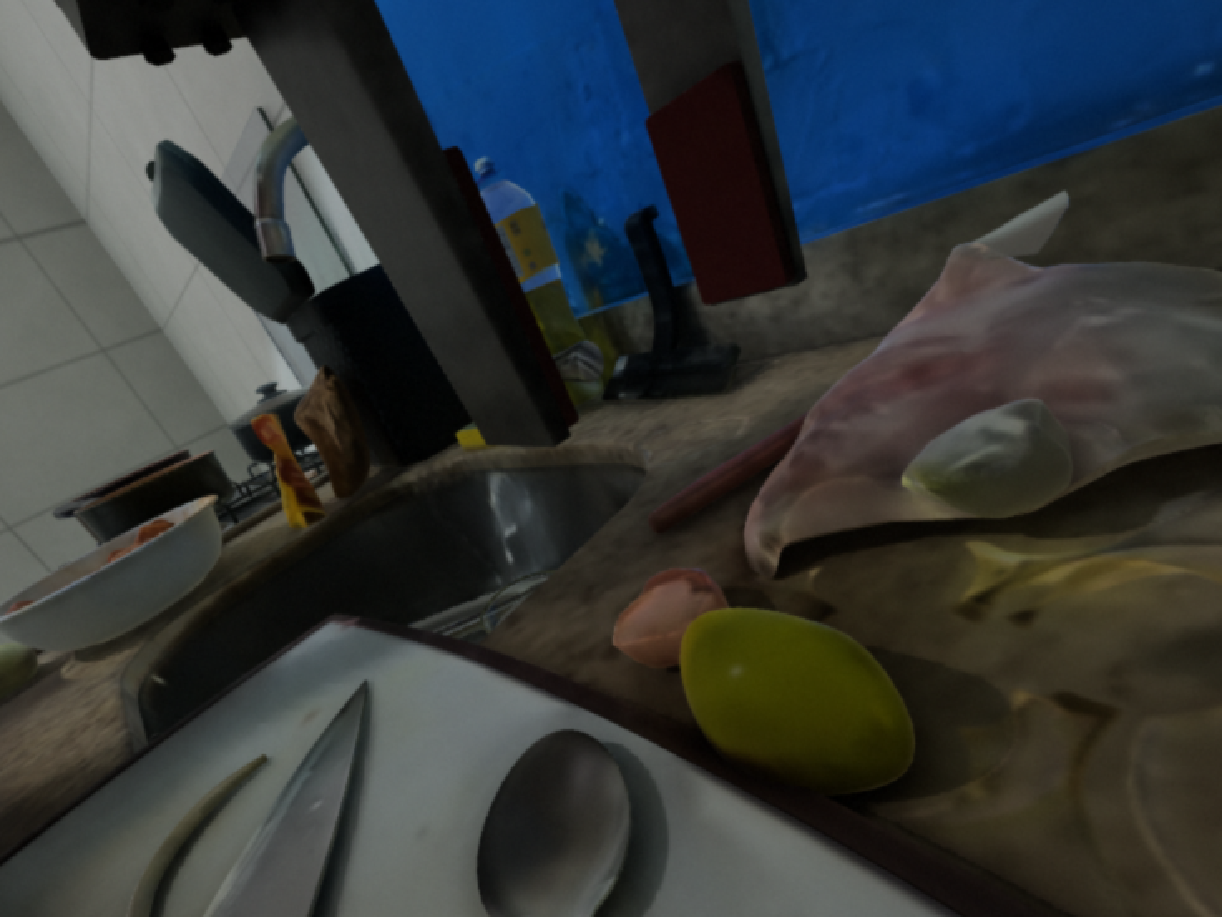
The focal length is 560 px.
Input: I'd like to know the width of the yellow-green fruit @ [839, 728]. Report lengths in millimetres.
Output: 37
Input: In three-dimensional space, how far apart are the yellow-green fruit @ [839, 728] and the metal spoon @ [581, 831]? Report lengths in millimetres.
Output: 66
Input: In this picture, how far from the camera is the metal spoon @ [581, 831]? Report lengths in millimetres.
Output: 136
